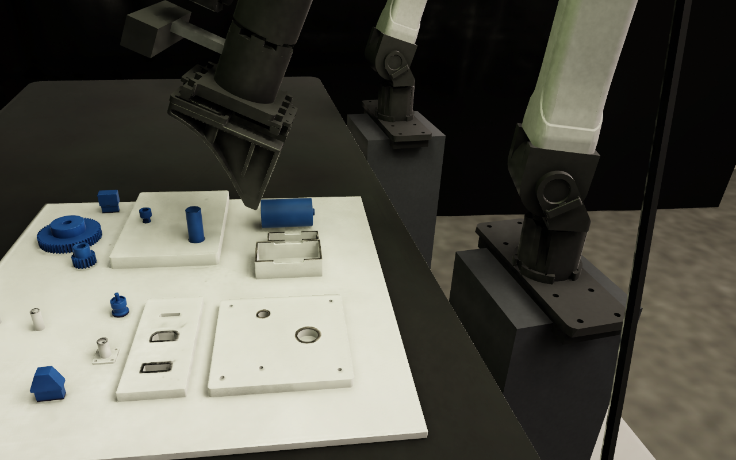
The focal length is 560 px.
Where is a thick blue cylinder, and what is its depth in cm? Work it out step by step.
Pixel: (284, 214)
Edges: (261, 214), (314, 211)
Size in the image = √((314 − 261)² + (214 − 211)²) = 53 px
Real size ≈ 6.2 cm
Distance = focal length × real size ÷ size in the image = 560 × 6.2 ÷ 53 = 65.5 cm
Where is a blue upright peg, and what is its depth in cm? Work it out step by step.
Pixel: (195, 229)
Edges: (192, 206), (197, 243)
Size in the image = √((197 − 192)² + (243 − 206)²) = 37 px
Real size ≈ 3.9 cm
Distance = focal length × real size ÷ size in the image = 560 × 3.9 ÷ 37 = 59.0 cm
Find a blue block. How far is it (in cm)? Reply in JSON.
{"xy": [44, 384], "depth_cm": 40.5}
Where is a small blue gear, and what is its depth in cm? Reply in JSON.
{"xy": [81, 250], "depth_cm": 55.8}
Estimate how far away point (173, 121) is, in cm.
97.6
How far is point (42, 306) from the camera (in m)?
0.510
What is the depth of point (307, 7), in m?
0.470
